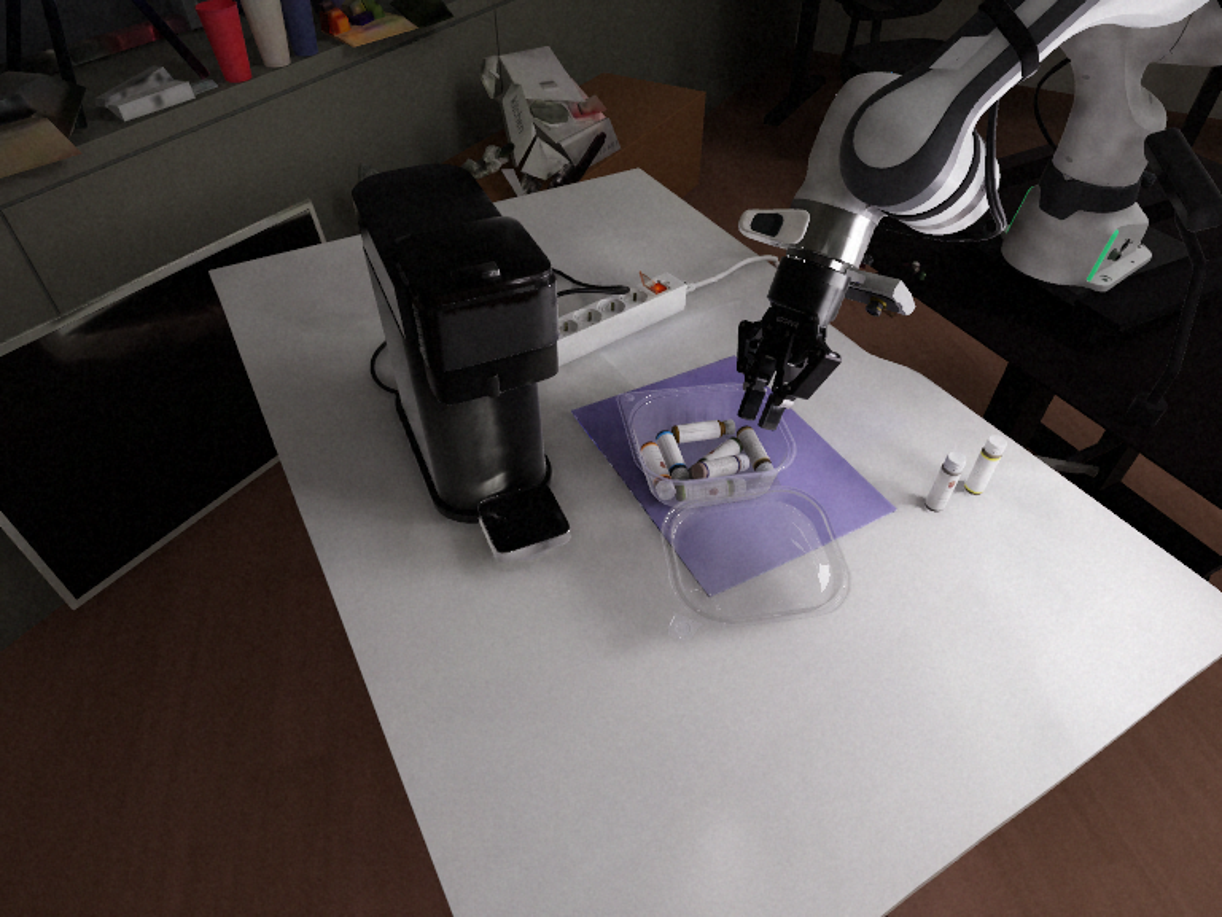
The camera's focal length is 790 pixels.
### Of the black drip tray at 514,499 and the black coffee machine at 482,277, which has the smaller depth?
The black coffee machine is in front.

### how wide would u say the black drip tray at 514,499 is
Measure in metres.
0.077 metres

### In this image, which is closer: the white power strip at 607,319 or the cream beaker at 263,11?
The white power strip, it seems.

